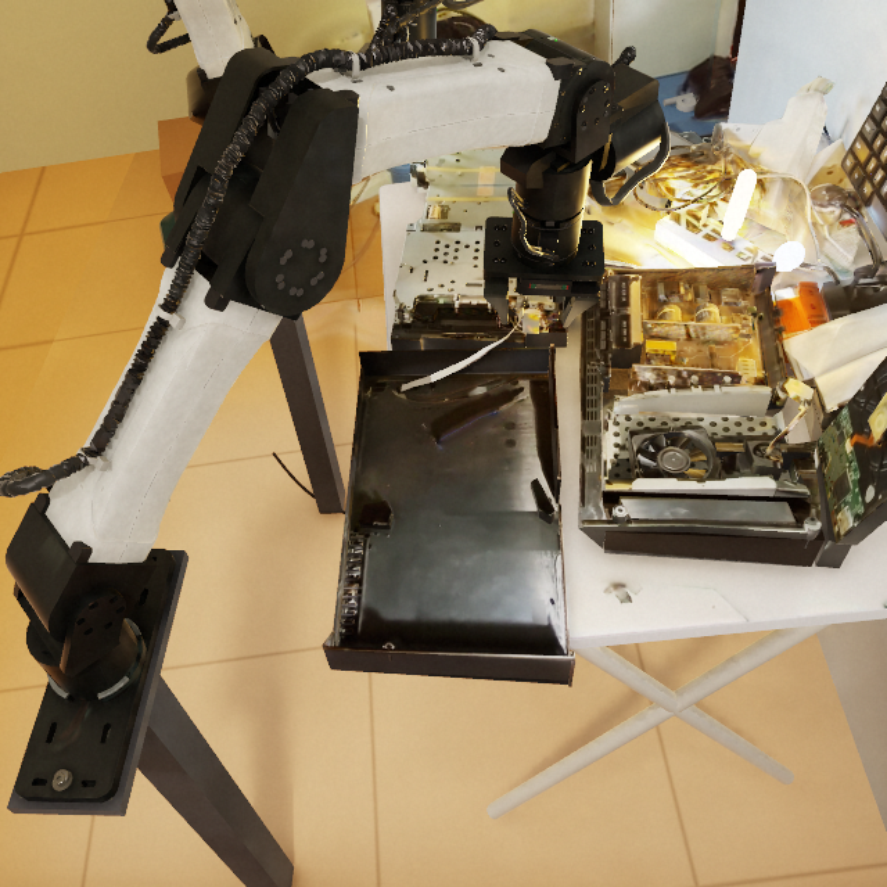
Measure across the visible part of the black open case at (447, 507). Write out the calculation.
True span ≈ 18.4 cm
Endpoints: (346, 500), (561, 515)
Span in the image = sqrt((561 - 346)^2 + (515 - 500)^2) = 216 px
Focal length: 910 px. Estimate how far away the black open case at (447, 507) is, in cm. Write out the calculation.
Distance from the camera = focal length * true span / span in the image = 910 * 18.4 / 216 = 77.5 cm
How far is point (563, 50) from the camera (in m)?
0.62
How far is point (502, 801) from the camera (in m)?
1.20
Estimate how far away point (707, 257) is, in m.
0.92
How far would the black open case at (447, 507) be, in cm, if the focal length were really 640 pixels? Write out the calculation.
Distance from the camera = focal length * true span / span in the image = 640 * 18.4 / 216 = 54.5 cm
